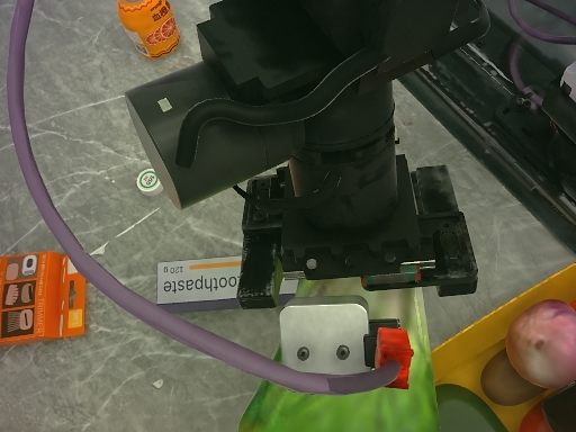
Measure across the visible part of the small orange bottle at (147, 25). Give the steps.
Physical span: about 6.4 cm
Opposite edges: (127, 33), (174, 16)
Span in pixels = sqrt((174 - 127)^2 + (33 - 16)^2) = 50 px
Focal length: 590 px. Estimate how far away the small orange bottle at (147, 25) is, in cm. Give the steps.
Depth = focal length * physical span / span in pixels = 590 * 6.4 / 50 = 75.5 cm
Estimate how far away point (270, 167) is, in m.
0.27
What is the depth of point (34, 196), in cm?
22.9
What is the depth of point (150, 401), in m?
0.62
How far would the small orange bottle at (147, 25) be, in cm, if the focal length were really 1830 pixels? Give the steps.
Depth = focal length * physical span / span in pixels = 1830 * 6.4 / 50 = 234.2 cm
